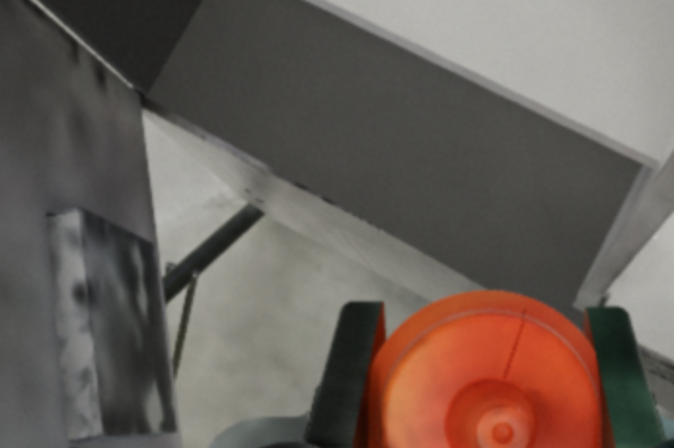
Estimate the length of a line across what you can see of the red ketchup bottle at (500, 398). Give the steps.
True size ~ 3.1 cm
Opposite edges: (368, 398), (599, 398)
Apparent size = 599 - 368 = 231 px
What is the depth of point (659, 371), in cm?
47.4
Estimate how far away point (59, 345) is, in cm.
37.7
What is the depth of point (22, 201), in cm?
36.7
